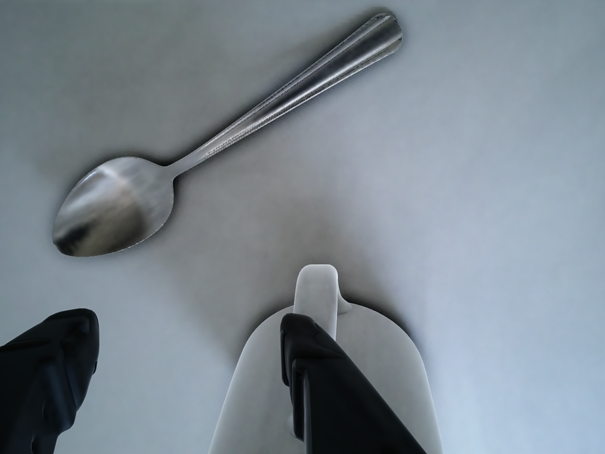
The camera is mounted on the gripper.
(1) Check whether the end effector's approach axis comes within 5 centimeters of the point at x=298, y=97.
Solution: yep
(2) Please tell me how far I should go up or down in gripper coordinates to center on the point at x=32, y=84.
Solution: The up/down move of the end effector in its own frame that lines it up with the point at x=32, y=84 is 2.1 centimeters up.
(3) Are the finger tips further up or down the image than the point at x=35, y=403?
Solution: The finger tips are further up in the image.
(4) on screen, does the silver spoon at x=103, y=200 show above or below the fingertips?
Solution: In the frame, the silver spoon at x=103, y=200 is above the fingertips.
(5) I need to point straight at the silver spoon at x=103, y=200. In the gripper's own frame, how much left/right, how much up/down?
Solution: It's 5.9 centimeters to the left and 2.2 centimeters down.
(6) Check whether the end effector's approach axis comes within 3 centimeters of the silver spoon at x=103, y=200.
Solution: nope
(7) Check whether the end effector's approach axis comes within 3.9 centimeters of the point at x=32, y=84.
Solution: nope
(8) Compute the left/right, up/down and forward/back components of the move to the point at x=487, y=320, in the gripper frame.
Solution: In the gripper's frame, the offset from the fingertips to the point at x=487, y=320 is 9.2 centimeters to the right, 7.2 centimeters down and 10.5 centimeters forward.
